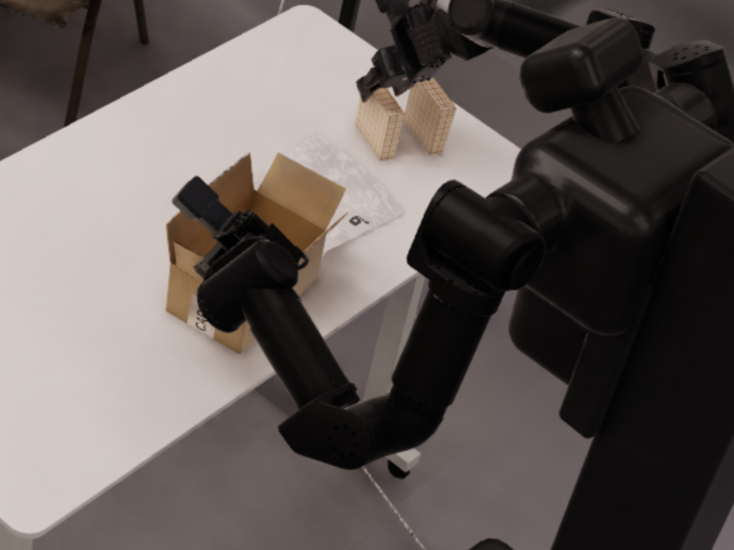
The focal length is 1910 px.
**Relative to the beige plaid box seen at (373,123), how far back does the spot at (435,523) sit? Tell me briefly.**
The spot at (435,523) sits 1.6 ft further back.

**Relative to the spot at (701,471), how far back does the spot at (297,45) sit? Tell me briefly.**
The spot at (297,45) sits 3.2 ft further back.

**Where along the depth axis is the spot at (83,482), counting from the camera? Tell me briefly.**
8.7 ft.

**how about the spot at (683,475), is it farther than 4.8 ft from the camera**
Yep

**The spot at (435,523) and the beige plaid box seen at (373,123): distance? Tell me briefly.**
~3.0 ft

